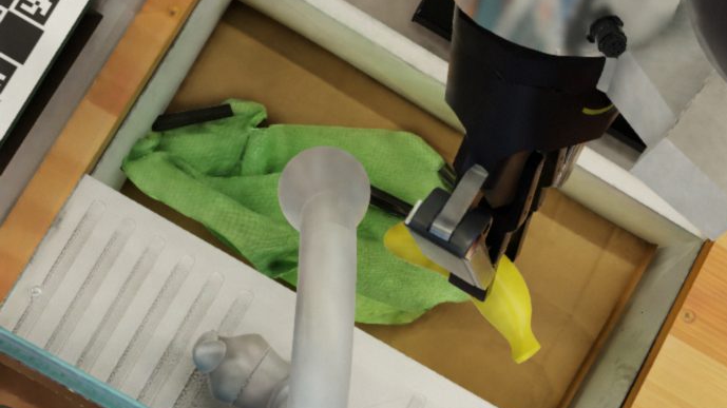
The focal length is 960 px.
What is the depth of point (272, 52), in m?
0.61
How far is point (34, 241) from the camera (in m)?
0.50
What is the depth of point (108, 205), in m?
0.51
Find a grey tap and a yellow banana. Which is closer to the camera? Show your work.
Grey tap: at (209, 350), depth ≈ 40.5 cm
Yellow banana: at (513, 315), depth ≈ 48.3 cm
Depths: 40.5 < 48.3
Closer: grey tap
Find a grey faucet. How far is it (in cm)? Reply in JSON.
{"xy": [319, 397], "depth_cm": 30.5}
